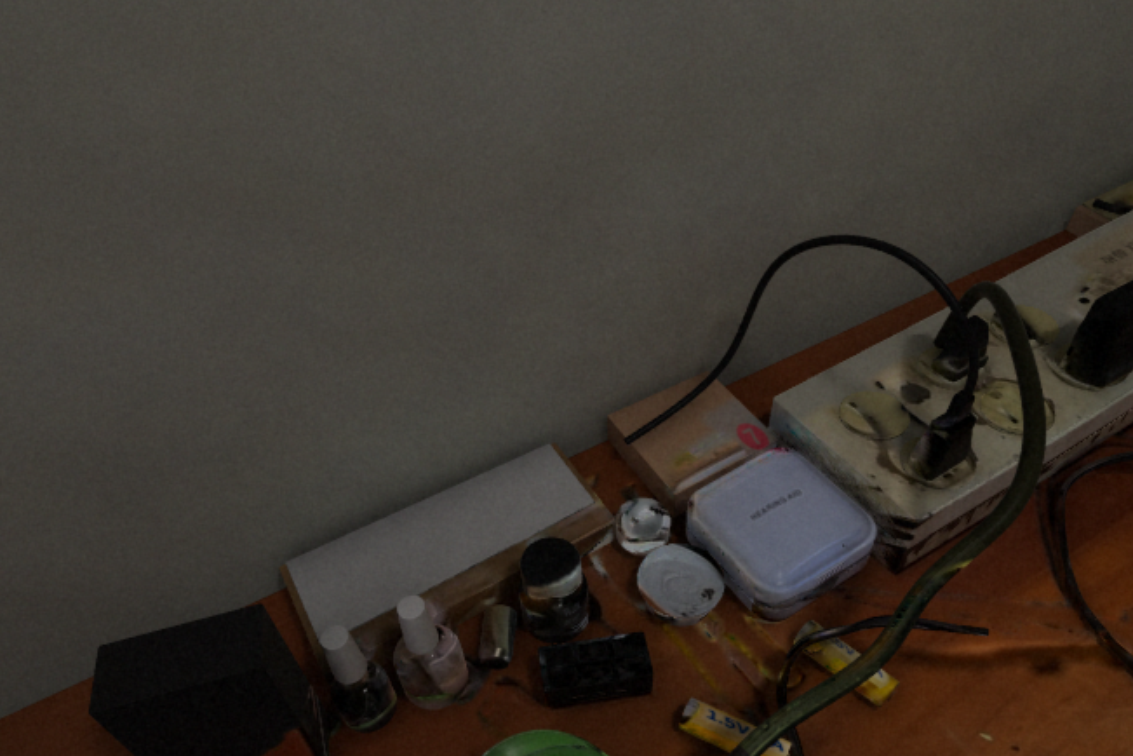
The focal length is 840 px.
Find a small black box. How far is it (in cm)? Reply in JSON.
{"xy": [622, 654], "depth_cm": 36.5}
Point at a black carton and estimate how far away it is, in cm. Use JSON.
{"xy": [197, 702], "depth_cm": 29.6}
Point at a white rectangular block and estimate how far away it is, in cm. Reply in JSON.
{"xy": [388, 558], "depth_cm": 40.7}
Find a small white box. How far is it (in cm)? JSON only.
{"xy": [777, 523], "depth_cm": 39.1}
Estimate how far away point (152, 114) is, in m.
0.256
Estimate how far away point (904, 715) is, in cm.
35.9
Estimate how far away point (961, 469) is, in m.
0.389
